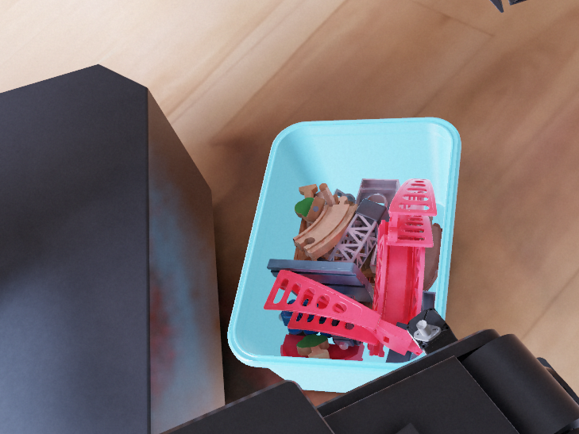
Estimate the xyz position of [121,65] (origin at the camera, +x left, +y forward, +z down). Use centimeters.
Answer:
(27.2, 137.9, -24.6)

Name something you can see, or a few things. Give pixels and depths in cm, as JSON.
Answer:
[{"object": "long red bridge ramp", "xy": [364, 321], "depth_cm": 85.0}, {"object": "green toy tree", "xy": [320, 343], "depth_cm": 93.1}, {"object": "grey lattice tower", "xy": [369, 217], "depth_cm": 97.2}, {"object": "curved wooden track", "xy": [311, 237], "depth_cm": 97.0}]

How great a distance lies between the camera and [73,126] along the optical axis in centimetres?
95.8

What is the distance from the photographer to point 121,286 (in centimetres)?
81.6

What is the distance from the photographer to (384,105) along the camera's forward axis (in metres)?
1.18

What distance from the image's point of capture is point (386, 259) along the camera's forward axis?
35.48 inches

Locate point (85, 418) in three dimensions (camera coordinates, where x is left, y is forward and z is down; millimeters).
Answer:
(179, 748, 177)

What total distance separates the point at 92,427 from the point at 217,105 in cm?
63.5

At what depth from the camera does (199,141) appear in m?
1.24

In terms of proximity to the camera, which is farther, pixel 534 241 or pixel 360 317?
pixel 534 241

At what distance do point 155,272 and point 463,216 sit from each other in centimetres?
40.9

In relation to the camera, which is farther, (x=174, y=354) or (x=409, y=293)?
(x=409, y=293)

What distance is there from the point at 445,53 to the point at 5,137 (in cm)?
60.7

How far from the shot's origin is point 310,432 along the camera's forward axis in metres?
0.35

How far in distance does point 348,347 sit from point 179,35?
0.67 meters

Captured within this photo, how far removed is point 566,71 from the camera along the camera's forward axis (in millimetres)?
1122

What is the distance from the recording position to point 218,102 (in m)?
1.27

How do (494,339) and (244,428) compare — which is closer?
(244,428)
